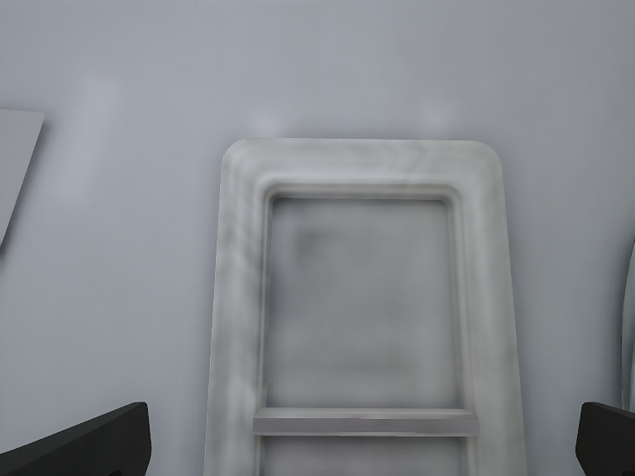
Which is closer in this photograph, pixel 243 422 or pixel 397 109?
pixel 243 422

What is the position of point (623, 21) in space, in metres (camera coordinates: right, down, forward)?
(0.110, -0.078, 0.154)

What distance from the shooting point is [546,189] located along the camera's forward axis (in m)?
0.140

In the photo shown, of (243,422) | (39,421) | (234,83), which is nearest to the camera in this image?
(243,422)

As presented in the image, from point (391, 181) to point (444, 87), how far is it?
5.5 cm

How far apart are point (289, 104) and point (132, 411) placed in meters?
0.103

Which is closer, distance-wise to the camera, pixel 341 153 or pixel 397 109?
pixel 341 153

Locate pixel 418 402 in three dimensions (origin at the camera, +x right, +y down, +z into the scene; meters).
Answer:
(0.026, 0.043, 0.111)

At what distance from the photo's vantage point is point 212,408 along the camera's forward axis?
0.103m

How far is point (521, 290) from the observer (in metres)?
0.134

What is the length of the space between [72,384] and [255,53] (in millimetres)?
121

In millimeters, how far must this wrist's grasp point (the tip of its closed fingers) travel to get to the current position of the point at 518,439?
37

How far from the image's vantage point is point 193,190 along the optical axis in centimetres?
13.9

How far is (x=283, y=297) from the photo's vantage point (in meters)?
0.116

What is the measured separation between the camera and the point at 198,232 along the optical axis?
0.136 m

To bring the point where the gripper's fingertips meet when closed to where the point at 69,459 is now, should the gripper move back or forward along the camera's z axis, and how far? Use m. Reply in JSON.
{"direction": "back", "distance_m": 0.031}

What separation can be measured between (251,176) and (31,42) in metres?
0.102

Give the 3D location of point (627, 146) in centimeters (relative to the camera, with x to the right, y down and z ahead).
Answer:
(10.4, -3.1, 14.4)

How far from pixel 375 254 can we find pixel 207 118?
7.3cm

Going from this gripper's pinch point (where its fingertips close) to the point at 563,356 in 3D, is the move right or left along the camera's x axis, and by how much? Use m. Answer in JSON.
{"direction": "right", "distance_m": 0.064}

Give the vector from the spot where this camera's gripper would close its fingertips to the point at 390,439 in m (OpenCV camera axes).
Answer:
(0.008, 0.008, 0.010)

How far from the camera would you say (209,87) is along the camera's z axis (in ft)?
0.479

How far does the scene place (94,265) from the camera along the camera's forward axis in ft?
0.437

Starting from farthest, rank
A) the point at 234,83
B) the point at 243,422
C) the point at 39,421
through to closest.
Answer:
the point at 234,83
the point at 39,421
the point at 243,422

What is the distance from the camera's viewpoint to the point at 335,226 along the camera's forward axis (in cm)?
12.0

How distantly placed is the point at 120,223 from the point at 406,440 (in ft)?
0.346

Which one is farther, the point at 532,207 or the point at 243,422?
the point at 532,207
